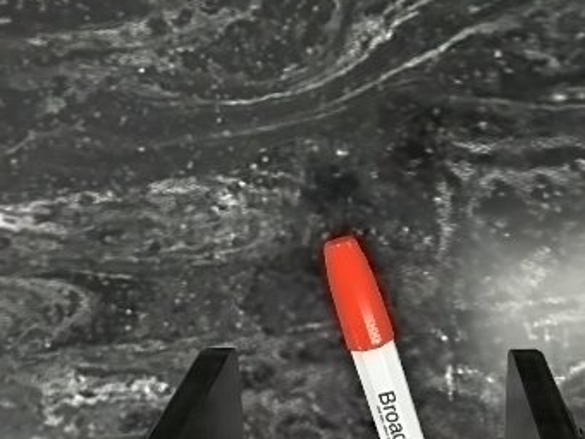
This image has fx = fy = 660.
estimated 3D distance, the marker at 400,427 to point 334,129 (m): 0.14
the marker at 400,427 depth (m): 0.30
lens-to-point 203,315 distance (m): 0.32
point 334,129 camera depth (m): 0.29
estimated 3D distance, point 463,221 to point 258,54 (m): 0.11
